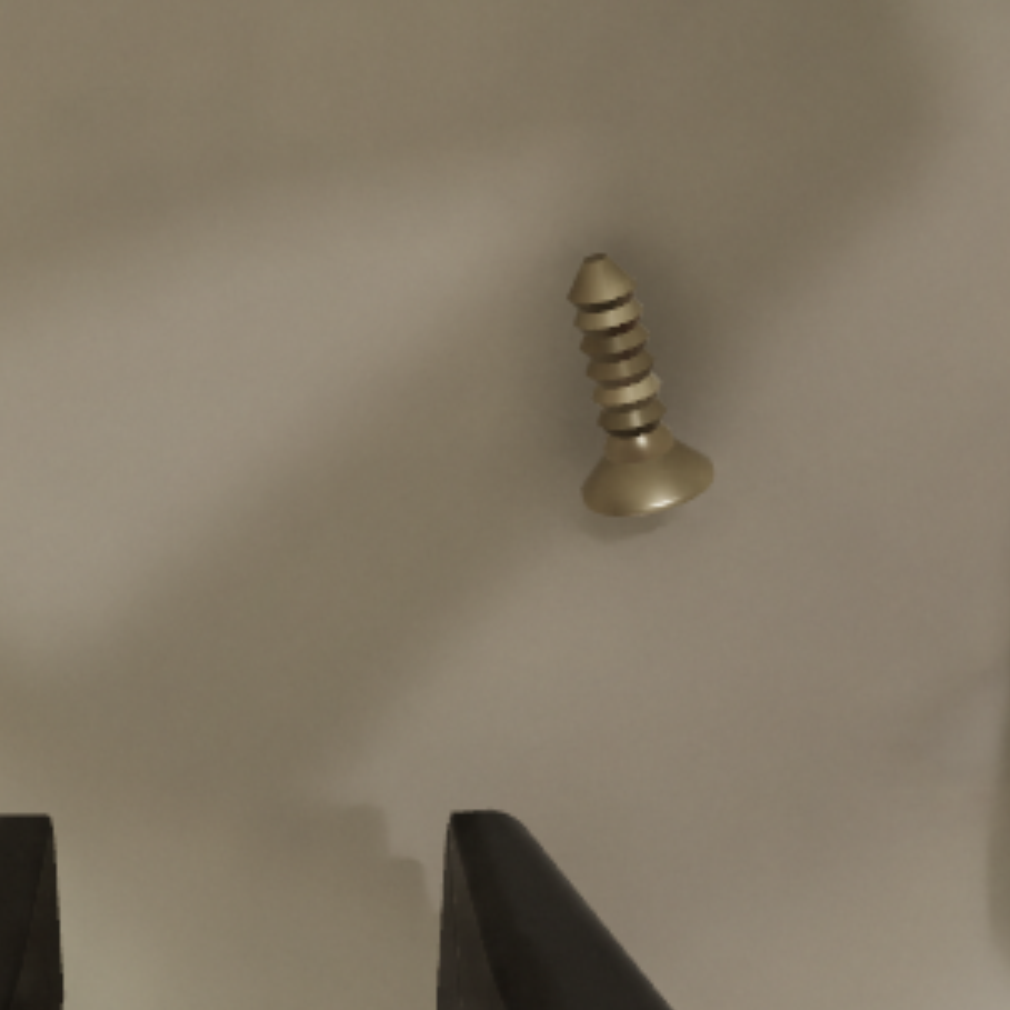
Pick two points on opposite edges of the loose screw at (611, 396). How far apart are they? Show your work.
Physical size ≈ 1.4 cm
Edge pixels: (569, 293), (659, 510)
Size in pixels = sqrt((659 - 569)^2 + (510 - 293)^2) = 235 px
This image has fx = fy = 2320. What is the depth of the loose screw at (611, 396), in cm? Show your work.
Depth = focal length * physical size / size in pixels = 2320 * 1.4 / 235 = 13.8 cm
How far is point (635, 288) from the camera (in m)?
0.133
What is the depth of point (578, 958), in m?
0.090
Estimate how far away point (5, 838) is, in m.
0.103
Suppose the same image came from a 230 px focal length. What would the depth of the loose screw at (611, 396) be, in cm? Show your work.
Depth = focal length * physical size / size in pixels = 230 * 1.4 / 235 = 1.4 cm
